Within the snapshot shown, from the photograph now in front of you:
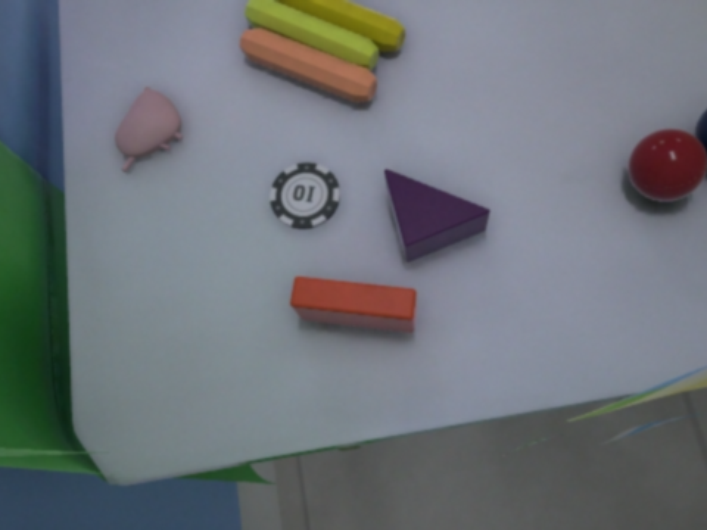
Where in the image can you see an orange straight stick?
(345,72)

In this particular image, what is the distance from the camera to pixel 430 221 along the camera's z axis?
32.7cm

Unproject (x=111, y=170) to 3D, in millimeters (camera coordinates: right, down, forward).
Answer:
(-142, -56, 387)

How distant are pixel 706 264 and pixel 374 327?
0.167 meters

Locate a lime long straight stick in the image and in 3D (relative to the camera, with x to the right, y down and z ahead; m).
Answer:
(280,13), at (-0.042, -0.146, 0.387)

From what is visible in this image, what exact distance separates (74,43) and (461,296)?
292 mm

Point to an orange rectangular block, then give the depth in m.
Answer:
(392,308), 0.311 m

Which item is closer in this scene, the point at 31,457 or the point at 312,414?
the point at 31,457

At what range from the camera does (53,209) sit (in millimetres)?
417

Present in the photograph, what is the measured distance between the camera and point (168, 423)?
0.336 meters

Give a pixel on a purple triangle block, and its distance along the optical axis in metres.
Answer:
[429, 225], 0.326 metres

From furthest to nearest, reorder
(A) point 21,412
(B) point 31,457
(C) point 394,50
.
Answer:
(C) point 394,50, (A) point 21,412, (B) point 31,457

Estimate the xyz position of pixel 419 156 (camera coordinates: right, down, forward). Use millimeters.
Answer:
(36, -60, 368)

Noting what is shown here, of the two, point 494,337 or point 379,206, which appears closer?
point 494,337

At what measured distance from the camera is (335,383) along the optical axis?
0.334 m

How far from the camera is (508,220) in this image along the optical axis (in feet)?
1.152

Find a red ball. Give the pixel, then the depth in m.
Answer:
[662,153], 0.317 m

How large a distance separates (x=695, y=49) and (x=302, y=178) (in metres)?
0.228

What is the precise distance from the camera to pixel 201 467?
1.075 feet

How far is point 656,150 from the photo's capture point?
1.047 feet

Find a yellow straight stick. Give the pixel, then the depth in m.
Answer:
(339, 9), 0.383 m

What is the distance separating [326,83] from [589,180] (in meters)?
0.153

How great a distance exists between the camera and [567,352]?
32.6 centimetres
